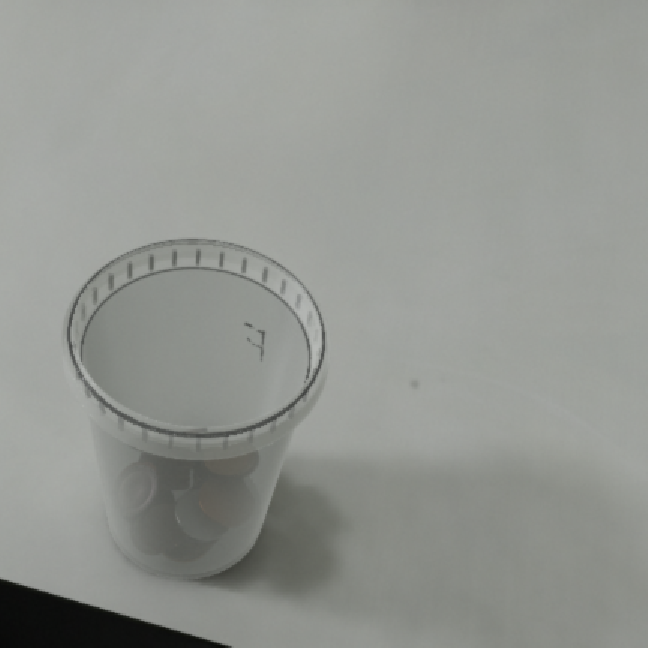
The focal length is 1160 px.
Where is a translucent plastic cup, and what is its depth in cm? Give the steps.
Location: (218, 399)
Edges: (165, 241), (253, 544)
Size in pixels = √((253 − 165)² + (544 − 241)²) = 316 px
Physical size ≈ 14.3 cm
Distance from the camera = focal length × physical size / size in pixels = 1160 × 14.3 / 316 = 52.5 cm
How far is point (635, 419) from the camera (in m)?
0.617
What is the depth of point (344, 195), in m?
0.706
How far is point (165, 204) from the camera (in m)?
0.684
